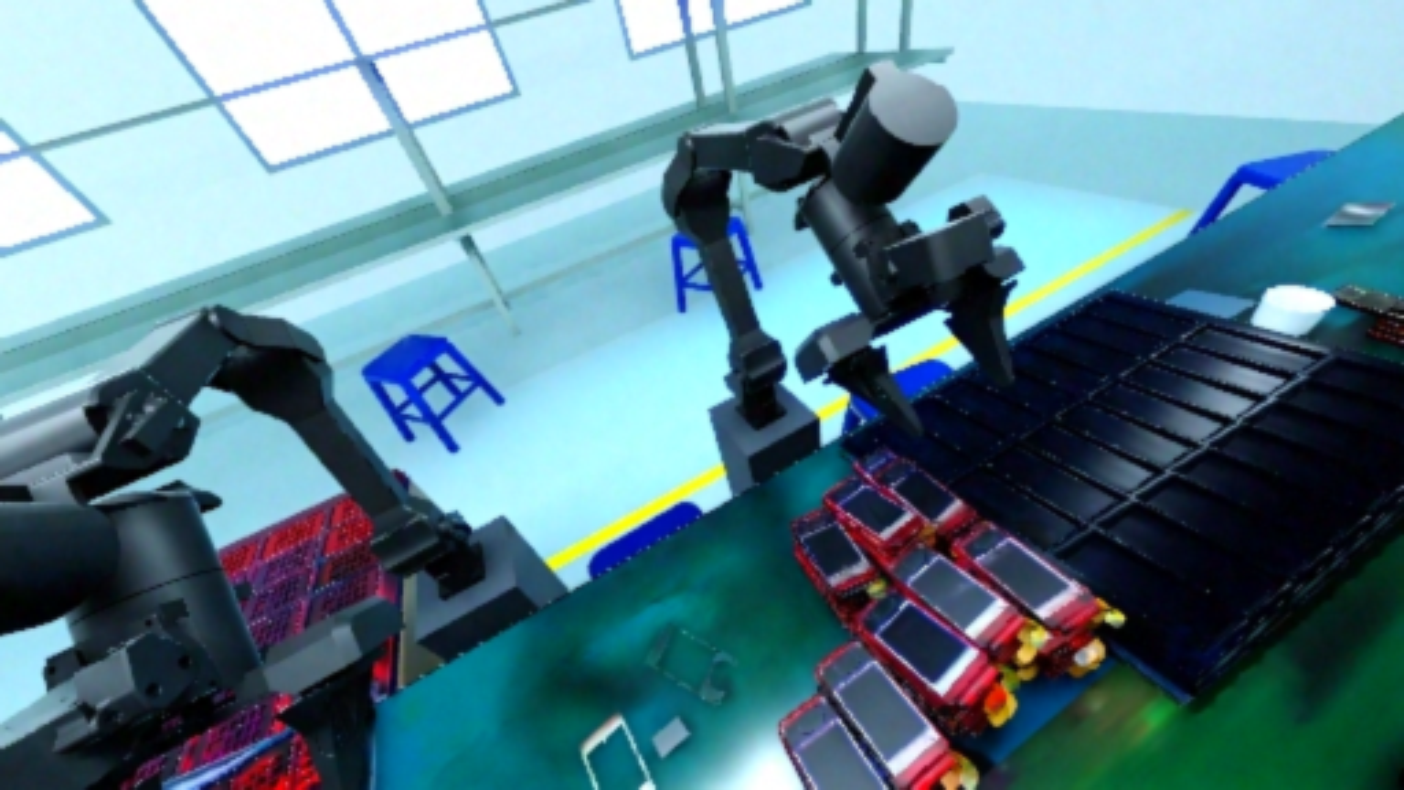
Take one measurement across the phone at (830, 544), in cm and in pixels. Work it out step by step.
Actual size ~ 11.1 cm
Opposite edges: (811, 513), (862, 595)
Size in the image = sqrt((862 - 811)**2 + (595 - 513)**2) = 97 px
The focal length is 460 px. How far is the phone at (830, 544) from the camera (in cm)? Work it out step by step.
Depth = focal length * actual size / size in the image = 460 * 11.1 / 97 = 52.6 cm
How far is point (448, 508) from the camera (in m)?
1.814
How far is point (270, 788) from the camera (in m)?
0.496
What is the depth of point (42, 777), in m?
0.175
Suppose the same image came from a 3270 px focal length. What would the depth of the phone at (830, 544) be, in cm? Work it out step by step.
Depth = focal length * actual size / size in the image = 3270 * 11.1 / 97 = 374.2 cm
